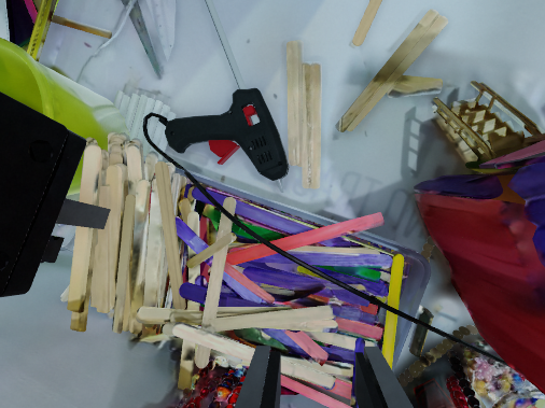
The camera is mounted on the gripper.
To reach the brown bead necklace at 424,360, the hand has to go right.
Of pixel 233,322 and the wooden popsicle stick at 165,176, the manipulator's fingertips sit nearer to pixel 233,322.
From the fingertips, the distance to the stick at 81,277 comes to 169 mm.
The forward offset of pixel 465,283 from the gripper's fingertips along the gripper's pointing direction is 114 mm.
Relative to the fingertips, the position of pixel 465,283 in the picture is higher.
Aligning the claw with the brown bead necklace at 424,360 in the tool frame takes 120 mm to the right and 122 mm down.
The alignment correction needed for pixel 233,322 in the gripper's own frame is 53 mm to the left and 48 mm down.
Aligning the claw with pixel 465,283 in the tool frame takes 117 mm to the right and 20 mm down.
